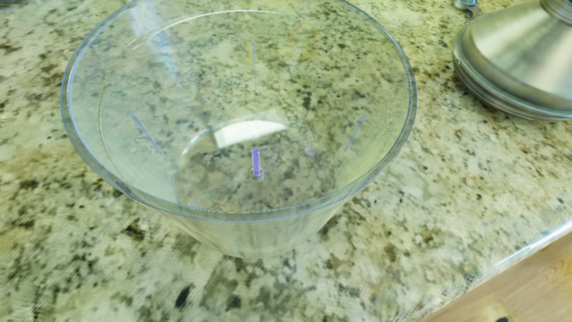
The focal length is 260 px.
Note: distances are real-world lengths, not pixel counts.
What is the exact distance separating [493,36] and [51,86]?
1.281 feet

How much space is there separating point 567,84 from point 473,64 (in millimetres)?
66

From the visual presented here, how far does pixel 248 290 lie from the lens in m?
0.15

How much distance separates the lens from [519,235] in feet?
0.61

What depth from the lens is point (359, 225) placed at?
18.1cm

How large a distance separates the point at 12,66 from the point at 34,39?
4.0 cm

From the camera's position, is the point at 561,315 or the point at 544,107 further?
the point at 561,315

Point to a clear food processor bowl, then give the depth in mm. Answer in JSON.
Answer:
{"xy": [210, 79], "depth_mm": 177}

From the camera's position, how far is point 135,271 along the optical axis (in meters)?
0.16

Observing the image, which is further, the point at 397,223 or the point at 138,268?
the point at 397,223

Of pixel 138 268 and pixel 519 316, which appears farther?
pixel 519 316

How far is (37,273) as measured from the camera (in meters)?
0.15

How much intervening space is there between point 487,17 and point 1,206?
1.373 feet

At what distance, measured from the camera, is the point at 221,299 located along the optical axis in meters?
0.15

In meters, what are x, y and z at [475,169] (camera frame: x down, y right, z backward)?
(0.007, 0.156, -0.212)

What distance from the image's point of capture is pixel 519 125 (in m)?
0.24

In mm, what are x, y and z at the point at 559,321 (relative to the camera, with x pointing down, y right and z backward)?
(610, 1043, -985)

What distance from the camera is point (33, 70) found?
0.24m
